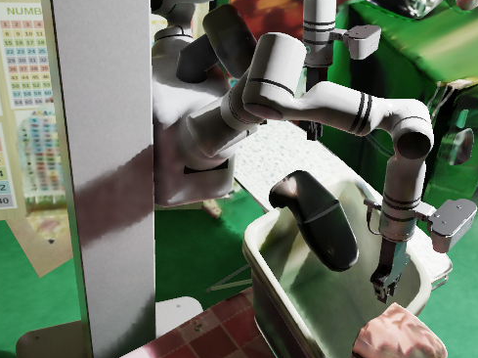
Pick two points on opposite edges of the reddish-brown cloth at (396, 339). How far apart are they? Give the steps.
True size: about 15.4 cm
Endpoints: (358, 331), (446, 350)
Size in the image = sqrt((446 - 358)^2 + (350 - 331)^2) = 90 px
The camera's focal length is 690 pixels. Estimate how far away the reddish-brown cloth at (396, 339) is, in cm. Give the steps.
Depth = focal length * true size / size in the image = 690 * 15.4 / 90 = 118.1 cm
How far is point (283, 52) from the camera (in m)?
0.920
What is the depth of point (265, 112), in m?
0.925
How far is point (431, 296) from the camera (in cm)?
262.7
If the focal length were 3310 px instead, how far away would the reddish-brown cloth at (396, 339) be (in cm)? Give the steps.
Depth = focal length * true size / size in the image = 3310 * 15.4 / 90 = 566.4 cm
